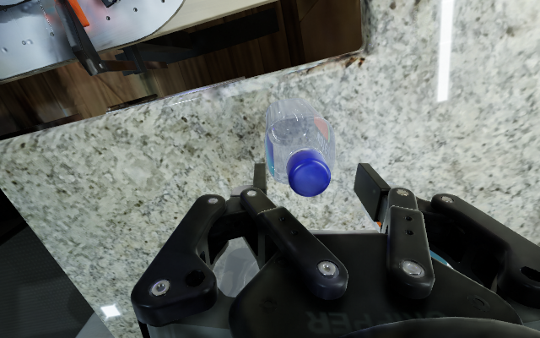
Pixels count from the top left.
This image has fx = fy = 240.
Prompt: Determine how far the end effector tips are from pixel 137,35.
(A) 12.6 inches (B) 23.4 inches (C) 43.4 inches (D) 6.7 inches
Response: (A)

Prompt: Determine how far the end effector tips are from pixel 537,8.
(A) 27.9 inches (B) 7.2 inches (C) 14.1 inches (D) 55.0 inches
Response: (C)

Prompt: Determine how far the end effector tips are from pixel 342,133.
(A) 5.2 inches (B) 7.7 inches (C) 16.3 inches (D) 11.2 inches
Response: (B)

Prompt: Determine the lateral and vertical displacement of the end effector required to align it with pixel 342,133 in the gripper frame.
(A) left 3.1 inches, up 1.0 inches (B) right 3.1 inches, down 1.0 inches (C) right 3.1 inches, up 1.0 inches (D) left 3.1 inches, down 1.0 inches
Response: (B)

